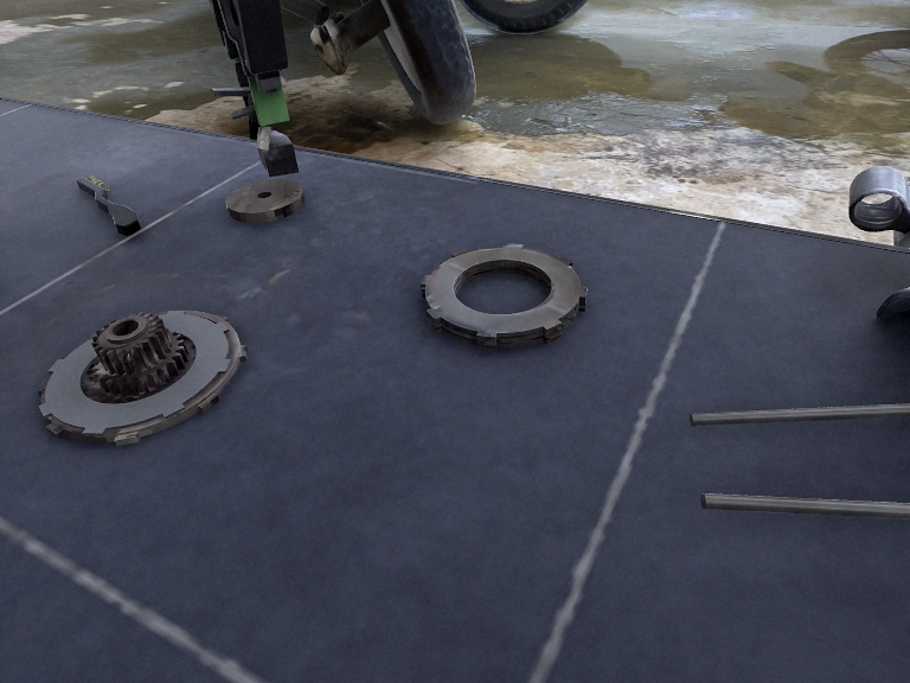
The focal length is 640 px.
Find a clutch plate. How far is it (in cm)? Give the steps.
Pixel: (561, 273)
Opposite edges: (426, 301), (580, 281)
Apparent span = √((580 - 426)² + (301 - 281)²) = 155 px
Physical span ≈ 9.8 cm
Depth = focal length × physical span / apparent span = 640 × 9.8 / 155 = 40.5 cm
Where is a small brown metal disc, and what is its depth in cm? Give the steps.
Pixel: (260, 205)
Opposite edges: (227, 210), (303, 191)
Apparent span = √((303 - 227)² + (210 - 191)²) = 78 px
Physical span ≈ 6.3 cm
Depth = focal length × physical span / apparent span = 640 × 6.3 / 78 = 51.7 cm
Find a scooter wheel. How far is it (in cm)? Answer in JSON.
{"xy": [423, 69], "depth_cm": 91.0}
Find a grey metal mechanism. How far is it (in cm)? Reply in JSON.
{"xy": [283, 161], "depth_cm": 52.0}
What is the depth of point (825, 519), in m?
0.272
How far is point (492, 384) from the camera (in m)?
0.351
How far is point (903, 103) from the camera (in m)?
1.084
